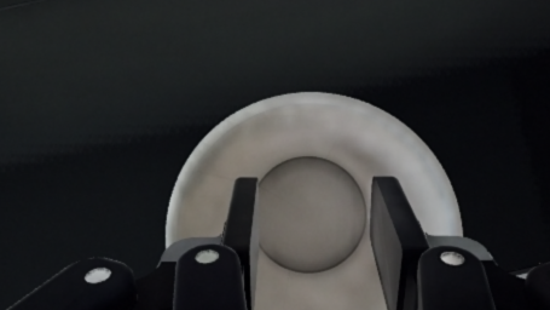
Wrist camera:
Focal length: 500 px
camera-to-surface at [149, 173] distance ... 27.6 centimeters
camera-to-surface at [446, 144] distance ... 27.1 centimeters
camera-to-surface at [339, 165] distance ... 25.4 centimeters
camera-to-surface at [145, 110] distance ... 27.8 centimeters
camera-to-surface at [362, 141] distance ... 18.2 centimeters
